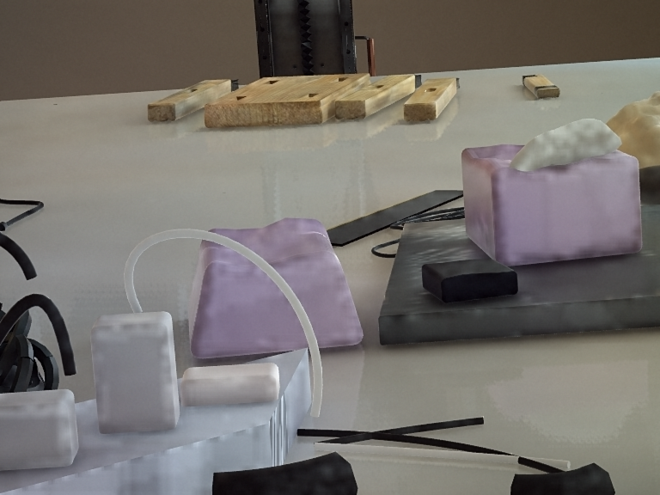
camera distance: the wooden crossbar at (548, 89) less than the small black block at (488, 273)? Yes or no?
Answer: no
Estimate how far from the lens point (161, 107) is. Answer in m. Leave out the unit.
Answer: 2.38
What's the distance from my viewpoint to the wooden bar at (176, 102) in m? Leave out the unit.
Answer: 2.38
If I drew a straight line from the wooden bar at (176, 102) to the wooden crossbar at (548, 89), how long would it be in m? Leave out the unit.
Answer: 0.42
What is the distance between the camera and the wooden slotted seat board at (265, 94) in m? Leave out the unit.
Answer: 2.36
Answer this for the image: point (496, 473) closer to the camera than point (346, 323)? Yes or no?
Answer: yes
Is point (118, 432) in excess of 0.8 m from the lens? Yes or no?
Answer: yes
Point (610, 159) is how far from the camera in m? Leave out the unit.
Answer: 1.39
